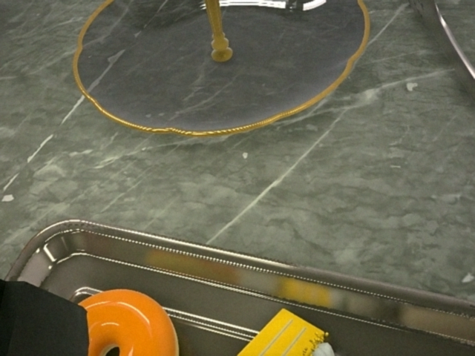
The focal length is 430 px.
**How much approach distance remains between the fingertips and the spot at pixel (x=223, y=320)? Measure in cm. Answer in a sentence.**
Looking down the gripper's axis, the fingertips are behind the spot at pixel (x=223, y=320) by 13.3 cm.

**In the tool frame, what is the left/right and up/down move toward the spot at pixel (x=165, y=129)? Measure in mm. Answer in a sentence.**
To center the spot at pixel (x=165, y=129) on the tool axis, the gripper moves 61 mm to the left and 12 mm down.

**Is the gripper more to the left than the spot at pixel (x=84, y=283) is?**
no

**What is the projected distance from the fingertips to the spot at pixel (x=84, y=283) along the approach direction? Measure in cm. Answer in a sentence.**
Along the gripper's pointing direction, the spot at pixel (x=84, y=283) lies ahead of the fingertips by 16.1 cm.

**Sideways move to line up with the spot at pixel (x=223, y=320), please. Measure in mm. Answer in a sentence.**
Measured left/right from the fingertips, the spot at pixel (x=223, y=320) sits 20 mm to the left.

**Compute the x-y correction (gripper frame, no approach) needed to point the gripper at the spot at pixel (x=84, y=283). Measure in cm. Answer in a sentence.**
The sideways and vertical offset from the gripper's axis to the spot at pixel (x=84, y=283) is 10.8 cm to the left and 9.8 cm down.

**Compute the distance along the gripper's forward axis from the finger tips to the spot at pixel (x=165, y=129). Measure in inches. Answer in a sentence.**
Only counting the approach direction, the spot at pixel (x=165, y=129) is forward of the fingertip plane by 8.5 in.

